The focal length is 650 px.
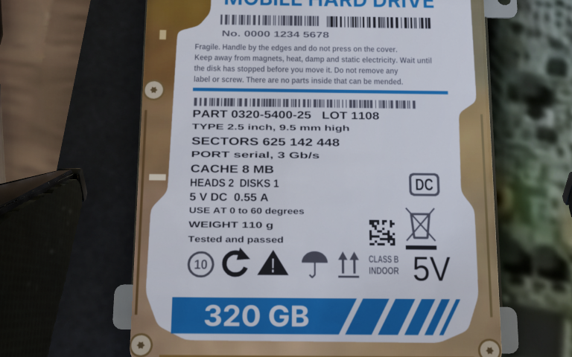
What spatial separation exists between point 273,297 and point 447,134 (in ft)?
0.155

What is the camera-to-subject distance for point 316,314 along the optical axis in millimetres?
123

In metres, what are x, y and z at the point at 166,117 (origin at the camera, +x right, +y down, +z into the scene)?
(-0.024, -0.012, 0.129)

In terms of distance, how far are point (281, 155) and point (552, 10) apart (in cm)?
9.3

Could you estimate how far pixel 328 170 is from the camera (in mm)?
128

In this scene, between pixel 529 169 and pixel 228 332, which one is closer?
pixel 228 332

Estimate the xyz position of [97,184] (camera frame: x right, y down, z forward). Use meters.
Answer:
(-0.040, 0.001, 0.137)

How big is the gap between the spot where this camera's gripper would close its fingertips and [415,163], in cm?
2.7

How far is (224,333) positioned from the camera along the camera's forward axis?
0.399 ft

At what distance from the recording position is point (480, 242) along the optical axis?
0.126 meters

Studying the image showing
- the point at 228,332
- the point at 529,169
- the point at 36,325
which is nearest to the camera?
the point at 36,325

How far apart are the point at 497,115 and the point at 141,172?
9.3 centimetres

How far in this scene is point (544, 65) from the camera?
0.169m

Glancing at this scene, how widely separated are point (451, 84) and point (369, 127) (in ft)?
0.063

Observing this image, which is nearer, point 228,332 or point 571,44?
point 228,332

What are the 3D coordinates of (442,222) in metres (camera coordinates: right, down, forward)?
(0.031, 0.008, 0.126)

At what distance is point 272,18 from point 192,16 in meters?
0.016

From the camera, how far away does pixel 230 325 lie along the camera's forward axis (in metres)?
0.122

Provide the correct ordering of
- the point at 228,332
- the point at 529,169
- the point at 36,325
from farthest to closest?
1. the point at 529,169
2. the point at 228,332
3. the point at 36,325

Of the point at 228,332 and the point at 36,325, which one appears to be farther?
the point at 228,332

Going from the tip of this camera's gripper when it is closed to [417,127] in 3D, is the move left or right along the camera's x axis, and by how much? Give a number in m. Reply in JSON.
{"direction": "right", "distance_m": 0.020}

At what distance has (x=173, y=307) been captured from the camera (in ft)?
0.401

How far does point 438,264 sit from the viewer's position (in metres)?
0.125

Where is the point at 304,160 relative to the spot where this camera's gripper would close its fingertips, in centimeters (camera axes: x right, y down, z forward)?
(-0.3, -0.4, 1.9)

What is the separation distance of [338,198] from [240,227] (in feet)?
0.065

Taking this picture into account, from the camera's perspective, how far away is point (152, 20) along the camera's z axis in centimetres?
13.3

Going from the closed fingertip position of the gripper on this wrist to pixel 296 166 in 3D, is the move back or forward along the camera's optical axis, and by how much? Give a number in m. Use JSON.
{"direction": "forward", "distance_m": 0.018}
